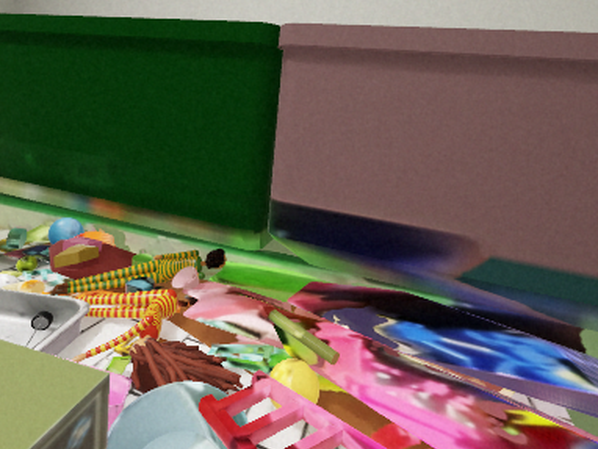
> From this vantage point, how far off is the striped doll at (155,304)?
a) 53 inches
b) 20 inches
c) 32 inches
b)
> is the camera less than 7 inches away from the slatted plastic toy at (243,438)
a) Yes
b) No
b)
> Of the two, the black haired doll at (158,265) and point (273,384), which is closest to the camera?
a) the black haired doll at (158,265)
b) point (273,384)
b)
